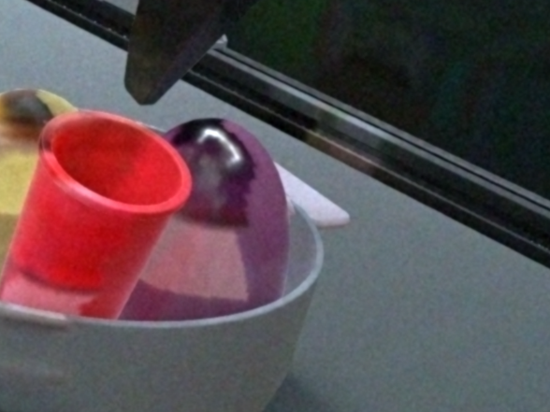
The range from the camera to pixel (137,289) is 237 mm.
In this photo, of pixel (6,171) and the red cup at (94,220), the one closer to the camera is the red cup at (94,220).
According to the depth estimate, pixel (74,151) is 206 mm from the camera.
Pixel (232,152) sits 234 mm from the camera.
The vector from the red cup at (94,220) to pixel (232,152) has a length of 54 mm.
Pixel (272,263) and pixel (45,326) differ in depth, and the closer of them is pixel (45,326).
